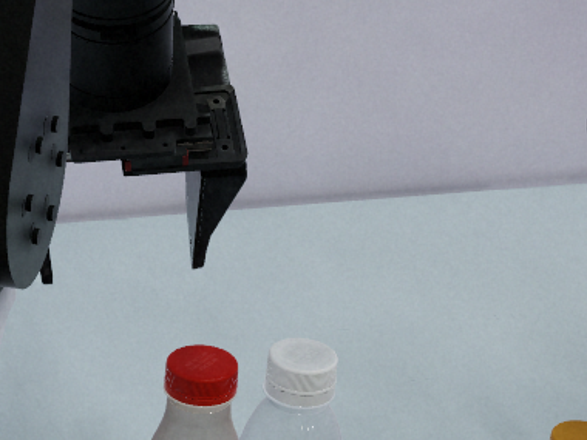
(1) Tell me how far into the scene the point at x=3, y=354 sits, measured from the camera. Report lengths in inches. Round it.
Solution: about 45 in
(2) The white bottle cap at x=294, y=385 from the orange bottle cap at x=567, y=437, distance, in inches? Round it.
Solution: about 9 in
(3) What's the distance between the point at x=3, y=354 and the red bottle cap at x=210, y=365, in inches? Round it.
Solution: about 13 in
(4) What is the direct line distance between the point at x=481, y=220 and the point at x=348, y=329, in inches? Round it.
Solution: about 11 in
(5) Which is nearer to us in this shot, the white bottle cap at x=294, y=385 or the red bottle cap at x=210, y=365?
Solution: the white bottle cap
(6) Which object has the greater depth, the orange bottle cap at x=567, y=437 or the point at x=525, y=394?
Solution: the point at x=525, y=394
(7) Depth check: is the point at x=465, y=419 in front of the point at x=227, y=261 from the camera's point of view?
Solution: yes
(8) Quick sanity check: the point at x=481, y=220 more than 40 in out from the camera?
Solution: yes
